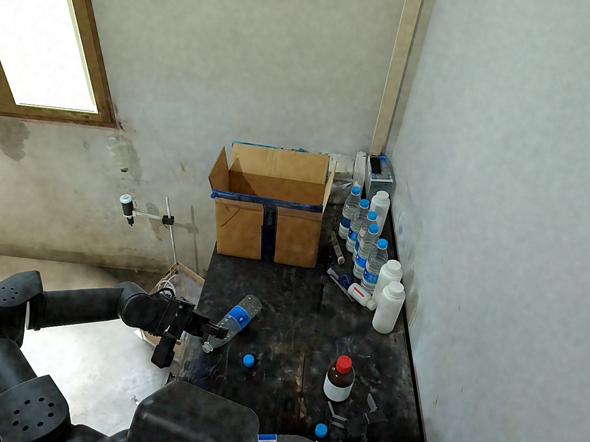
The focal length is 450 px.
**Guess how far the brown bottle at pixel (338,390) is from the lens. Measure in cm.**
Around 114 centimeters.

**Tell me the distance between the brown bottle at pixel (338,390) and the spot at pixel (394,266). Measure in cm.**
Around 40 centimeters.

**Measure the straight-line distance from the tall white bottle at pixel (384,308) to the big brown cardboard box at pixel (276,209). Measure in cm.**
Around 44 centimeters.

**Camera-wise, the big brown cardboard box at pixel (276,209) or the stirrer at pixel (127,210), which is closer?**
The big brown cardboard box.

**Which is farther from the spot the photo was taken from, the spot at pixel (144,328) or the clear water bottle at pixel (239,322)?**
The clear water bottle at pixel (239,322).

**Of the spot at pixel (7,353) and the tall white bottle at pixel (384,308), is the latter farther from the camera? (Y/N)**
Y.

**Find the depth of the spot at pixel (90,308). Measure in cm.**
Around 95 centimeters.

